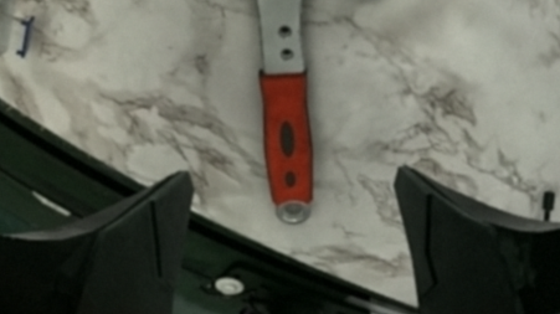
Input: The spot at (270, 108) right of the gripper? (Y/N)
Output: N
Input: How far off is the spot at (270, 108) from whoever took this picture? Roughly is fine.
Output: 0.21m
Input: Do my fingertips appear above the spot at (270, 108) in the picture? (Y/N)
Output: N
